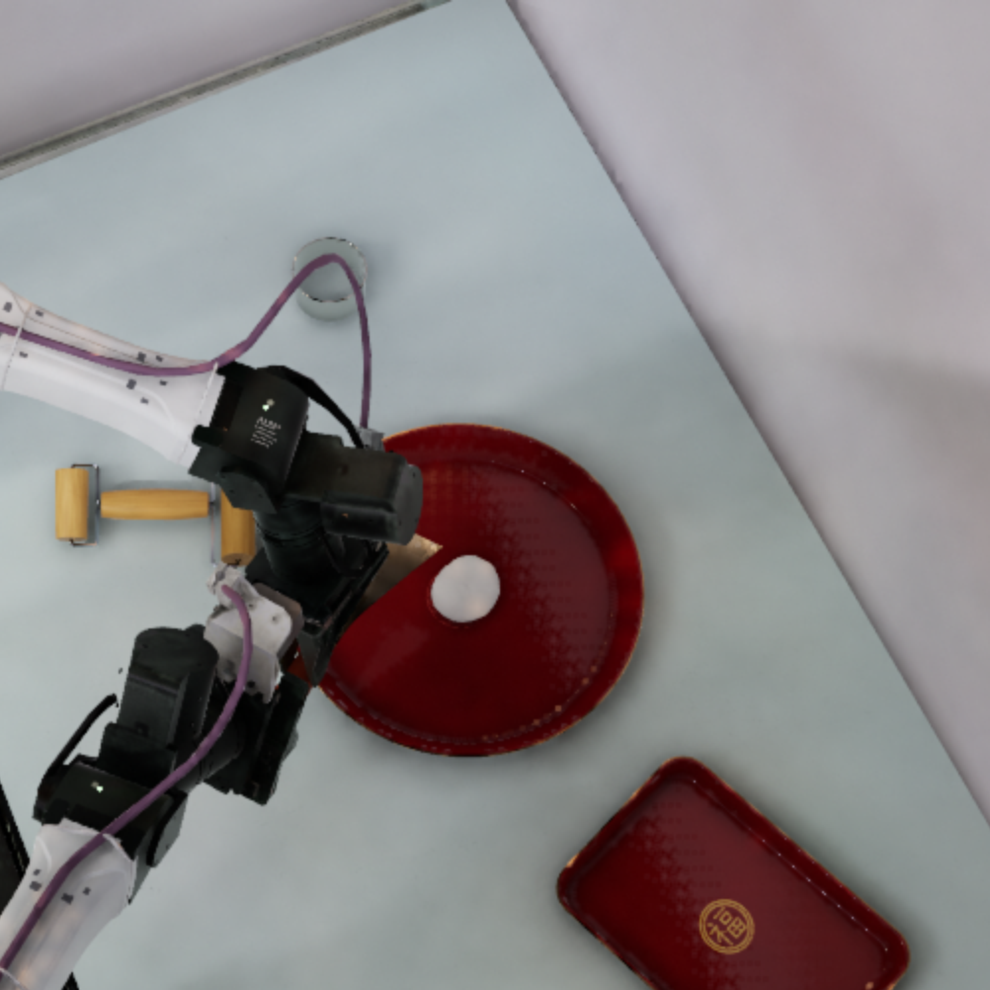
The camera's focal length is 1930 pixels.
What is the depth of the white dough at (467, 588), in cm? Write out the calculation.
Physical span ≈ 6.0 cm
Endpoints: (442, 614), (491, 565)
Span in the image = √((491 - 442)² + (614 - 565)²) = 69 px
Depth = focal length · physical span / span in the image = 1930 · 6.0 / 69 = 167.8 cm
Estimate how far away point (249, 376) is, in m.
1.312
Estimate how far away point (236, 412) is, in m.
1.302
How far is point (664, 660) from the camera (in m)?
1.611
